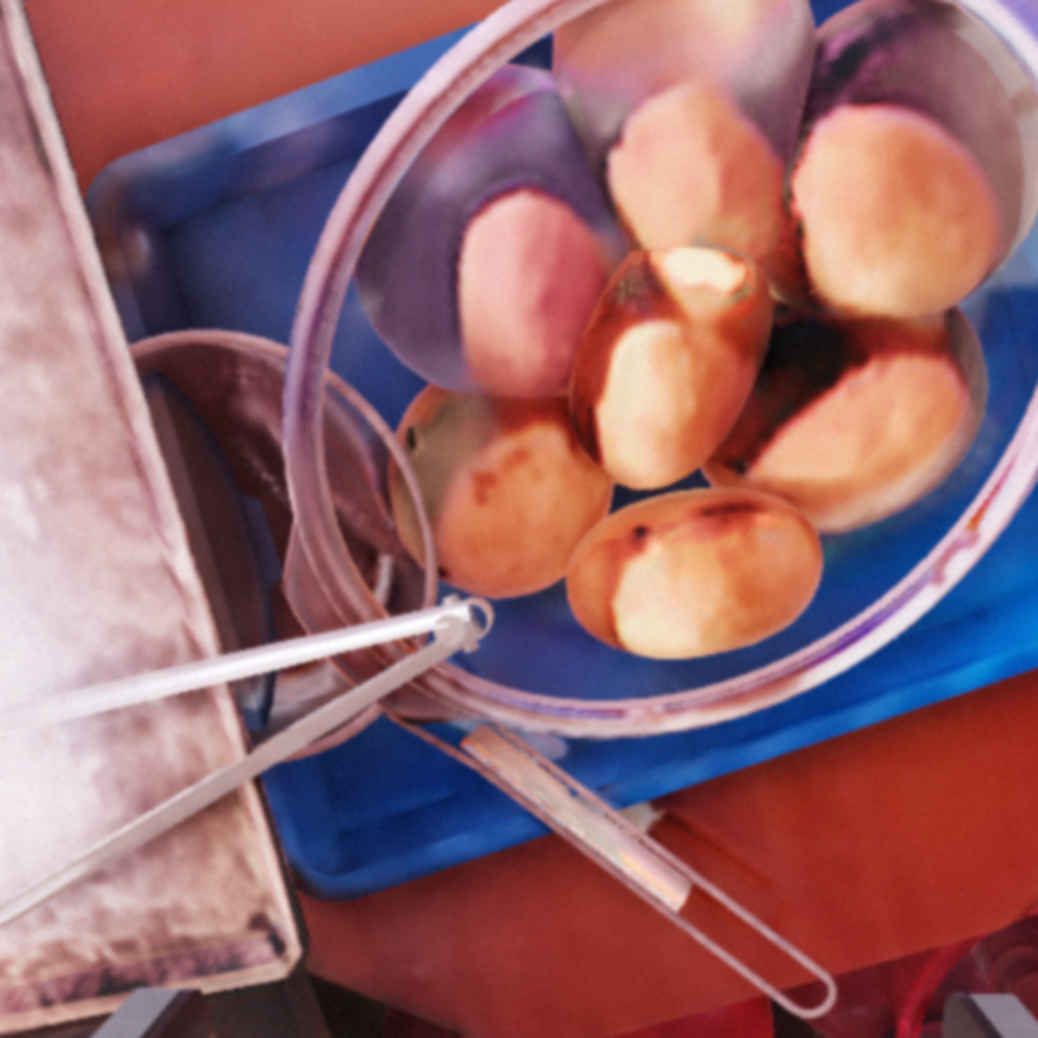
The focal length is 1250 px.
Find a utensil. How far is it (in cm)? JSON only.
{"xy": [607, 844], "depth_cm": 48.8}
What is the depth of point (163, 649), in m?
0.40
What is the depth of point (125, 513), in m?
0.39
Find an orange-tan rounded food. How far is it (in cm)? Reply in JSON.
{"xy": [535, 500], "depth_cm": 43.9}
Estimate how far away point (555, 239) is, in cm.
40.8
